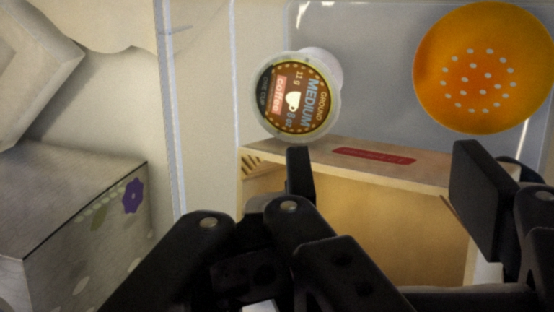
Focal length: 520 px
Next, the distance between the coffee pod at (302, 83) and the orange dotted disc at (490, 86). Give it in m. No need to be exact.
About 0.10 m apart.
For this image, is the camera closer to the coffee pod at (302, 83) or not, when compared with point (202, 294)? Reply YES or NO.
NO
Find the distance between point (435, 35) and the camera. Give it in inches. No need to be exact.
Around 11 in.
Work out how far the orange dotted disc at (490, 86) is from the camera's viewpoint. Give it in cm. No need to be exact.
Close to 27 cm.
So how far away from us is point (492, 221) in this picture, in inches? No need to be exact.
About 5 in from the camera.
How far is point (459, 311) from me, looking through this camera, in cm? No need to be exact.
The depth is 9 cm.
